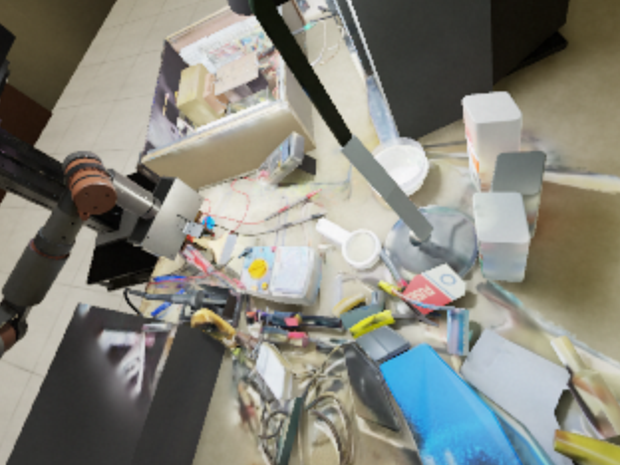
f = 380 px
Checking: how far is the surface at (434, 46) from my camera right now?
roughly 56.5 cm
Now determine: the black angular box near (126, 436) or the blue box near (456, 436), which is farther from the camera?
the black angular box
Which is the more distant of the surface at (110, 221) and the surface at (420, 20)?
the surface at (110, 221)
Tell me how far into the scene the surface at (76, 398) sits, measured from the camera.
roughly 67.0 cm
